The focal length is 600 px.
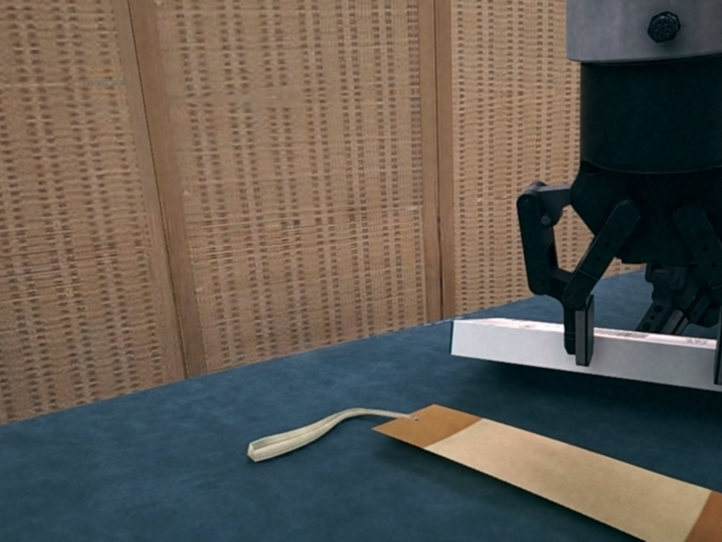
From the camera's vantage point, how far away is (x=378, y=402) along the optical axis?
0.409 meters

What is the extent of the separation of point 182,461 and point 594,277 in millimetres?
252

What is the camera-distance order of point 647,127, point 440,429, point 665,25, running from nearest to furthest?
point 665,25, point 647,127, point 440,429

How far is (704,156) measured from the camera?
25.6 cm

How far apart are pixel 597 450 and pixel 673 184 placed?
0.150 m

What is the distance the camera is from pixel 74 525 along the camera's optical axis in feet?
0.968

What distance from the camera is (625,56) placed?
0.247 metres

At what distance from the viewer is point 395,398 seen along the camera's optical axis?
414 mm

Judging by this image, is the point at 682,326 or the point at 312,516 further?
the point at 682,326

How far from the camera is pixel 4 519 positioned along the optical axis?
0.303m

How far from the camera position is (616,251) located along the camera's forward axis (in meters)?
0.305

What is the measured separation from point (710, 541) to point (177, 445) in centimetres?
28.2

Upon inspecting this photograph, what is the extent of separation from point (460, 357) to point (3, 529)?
32.0 centimetres

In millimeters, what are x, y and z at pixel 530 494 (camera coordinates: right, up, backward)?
(84, -111, -301)

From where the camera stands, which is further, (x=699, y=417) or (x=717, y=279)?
(x=699, y=417)

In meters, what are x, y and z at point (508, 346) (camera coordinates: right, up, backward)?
(0.094, -0.048, -0.385)

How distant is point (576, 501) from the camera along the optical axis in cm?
28.0
